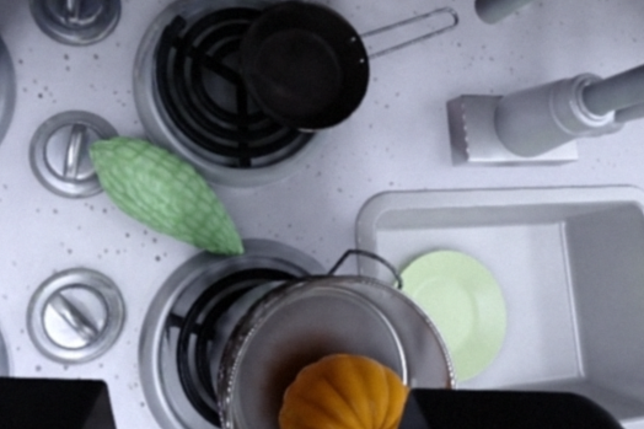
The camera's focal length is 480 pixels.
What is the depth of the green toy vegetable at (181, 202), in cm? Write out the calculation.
True size ≈ 9.1 cm
Edges: (89, 151), (238, 234)
Size in pixels = √((238 − 89)² + (234 − 151)²) = 171 px
Distance = focal length × true size / size in pixels = 480 × 9.1 / 171 = 25.5 cm
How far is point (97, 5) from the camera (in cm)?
28.1
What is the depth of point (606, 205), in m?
0.361
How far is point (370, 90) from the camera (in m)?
0.325
